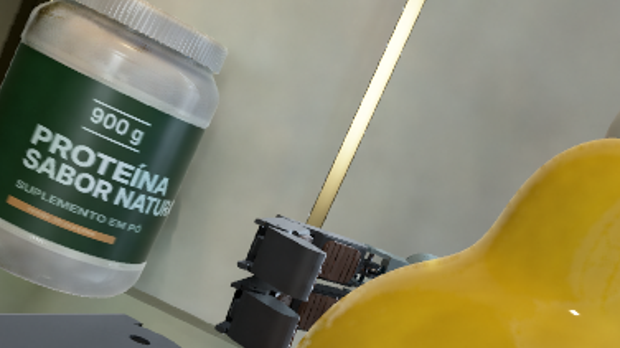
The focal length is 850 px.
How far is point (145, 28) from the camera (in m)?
0.514
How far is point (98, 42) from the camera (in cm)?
50.4
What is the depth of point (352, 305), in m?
0.142
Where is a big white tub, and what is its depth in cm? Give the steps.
Pixel: (96, 205)
Edges: (24, 278), (137, 31)
Apparent size = √((137 - 24)² + (278 - 31)²) = 272 px
Actual size ≈ 16.7 cm
Depth = focal length · actual size / apparent size = 850 · 16.7 / 272 = 52.2 cm
